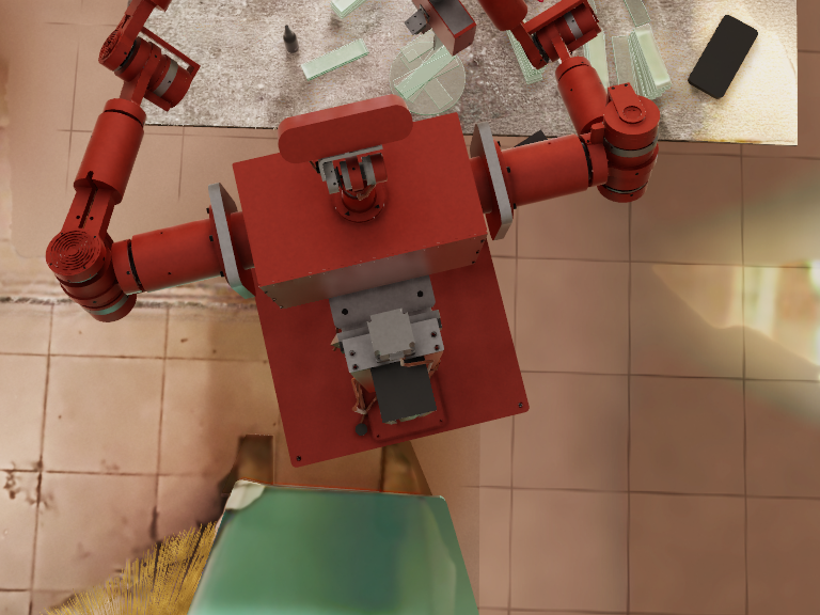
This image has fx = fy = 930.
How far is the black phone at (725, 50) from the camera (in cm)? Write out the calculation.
Physical size ≈ 15.5 cm
Edge pixels: (703, 91), (742, 22)
Size in pixels = √((742 − 703)² + (91 − 22)²) = 79 px
Depth = focal length × physical size ÷ size in pixels = 930 × 15.5 ÷ 79 = 182.5 cm
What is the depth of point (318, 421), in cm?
214.0
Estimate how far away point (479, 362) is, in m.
2.160
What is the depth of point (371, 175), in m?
1.078
